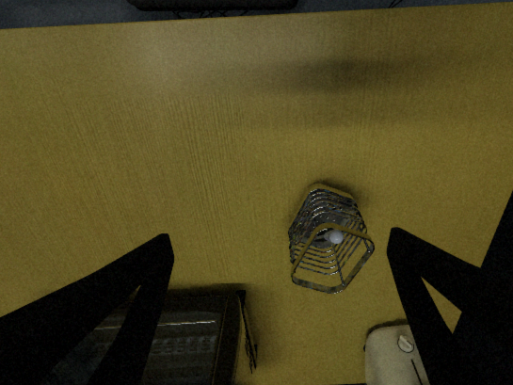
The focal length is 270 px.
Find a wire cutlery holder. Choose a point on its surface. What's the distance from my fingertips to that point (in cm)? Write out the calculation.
Where the fingertips would meet: pixel (280, 242), depth: about 11.2 cm
Wire cutlery holder: pixel (320, 219), depth: about 41.1 cm
Ahead = object depth - fingertip depth = 41.1 - 11.2 = 29.9 cm
Right of the fingertips: about 5.8 cm
Down from the fingertips: about 5.0 cm
Distance = sqrt(ahead^2 + right^2 + down^2) = sqrt(29.9^2 + 5.8^2 + 5.0^2) = 30.9 cm
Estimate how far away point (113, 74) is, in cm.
31.8
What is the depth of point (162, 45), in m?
0.305
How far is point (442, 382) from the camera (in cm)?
7.9
